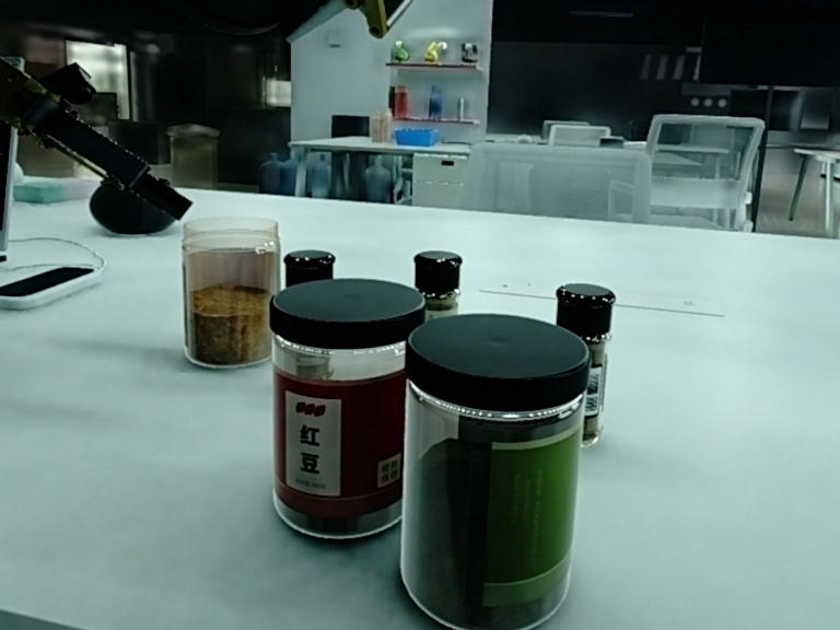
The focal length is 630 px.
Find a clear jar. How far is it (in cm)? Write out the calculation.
Pixel: (512, 499)
Edge pixels: (402, 503), (575, 516)
Apparent span = √((575 - 402)² + (516 - 503)²) = 173 px
Real span ≈ 7.8 cm
Depth = focal length · real span / apparent span = 630 · 7.8 / 173 = 28.4 cm
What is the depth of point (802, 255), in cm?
111.6
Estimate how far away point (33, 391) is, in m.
0.480
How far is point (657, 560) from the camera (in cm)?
32.5
